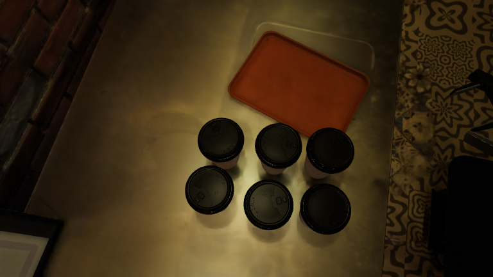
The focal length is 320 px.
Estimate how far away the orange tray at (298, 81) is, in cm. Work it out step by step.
Real span ≈ 30.5 cm
Opposite edges: (246, 58), (354, 114)
Span in the image = √((354 − 246)² + (114 − 58)²) = 122 px
Depth = focal length × real span / span in the image = 320 × 30.5 / 122 = 80.0 cm
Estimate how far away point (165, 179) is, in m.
0.732
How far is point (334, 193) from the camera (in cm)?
57.1
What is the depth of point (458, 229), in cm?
119.5
